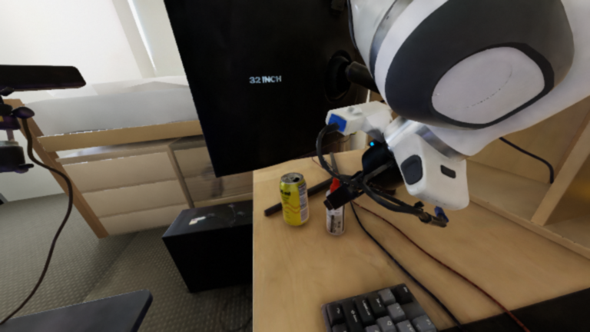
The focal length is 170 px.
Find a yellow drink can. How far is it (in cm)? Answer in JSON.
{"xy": [298, 210], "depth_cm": 40.6}
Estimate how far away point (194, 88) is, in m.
0.344
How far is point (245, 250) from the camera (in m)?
0.956
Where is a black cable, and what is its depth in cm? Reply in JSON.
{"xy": [462, 329], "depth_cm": 22.4}
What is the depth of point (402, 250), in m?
0.345
